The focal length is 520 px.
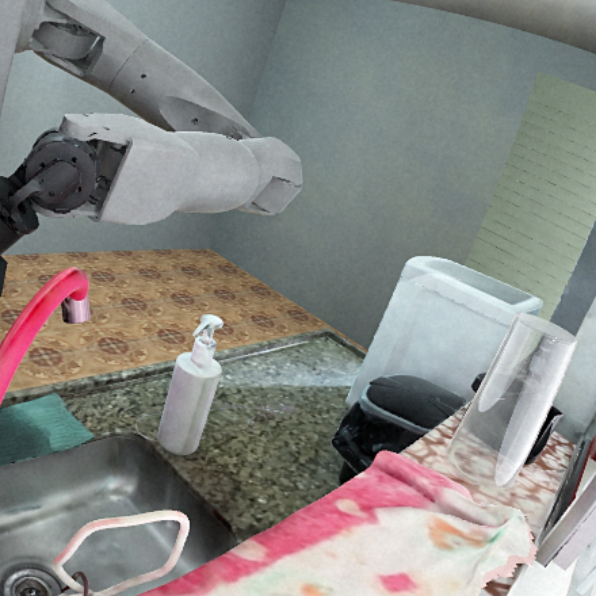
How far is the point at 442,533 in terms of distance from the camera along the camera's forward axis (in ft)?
1.36

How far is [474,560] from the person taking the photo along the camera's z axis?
381 millimetres

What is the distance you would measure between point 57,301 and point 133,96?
0.51 metres

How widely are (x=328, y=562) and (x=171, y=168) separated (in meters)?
0.39

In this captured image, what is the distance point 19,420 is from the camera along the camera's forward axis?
0.74 metres

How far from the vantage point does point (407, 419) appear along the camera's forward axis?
78.9cm

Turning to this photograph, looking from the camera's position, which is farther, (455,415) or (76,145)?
(455,415)

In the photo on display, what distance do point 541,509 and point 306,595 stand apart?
1.064ft

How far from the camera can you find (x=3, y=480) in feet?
2.20

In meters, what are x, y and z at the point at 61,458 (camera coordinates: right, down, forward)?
(-0.377, 0.260, 0.749)

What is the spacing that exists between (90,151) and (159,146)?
0.269ft

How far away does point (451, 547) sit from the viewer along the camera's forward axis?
1.307 feet

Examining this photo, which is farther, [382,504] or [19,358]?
[382,504]

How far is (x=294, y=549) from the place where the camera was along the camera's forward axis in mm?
353

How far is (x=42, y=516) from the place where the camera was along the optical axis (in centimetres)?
72.2

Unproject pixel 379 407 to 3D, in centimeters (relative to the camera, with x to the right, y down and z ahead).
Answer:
(13.3, 17.3, 81.4)

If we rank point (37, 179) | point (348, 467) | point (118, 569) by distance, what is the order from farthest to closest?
point (348, 467), point (118, 569), point (37, 179)
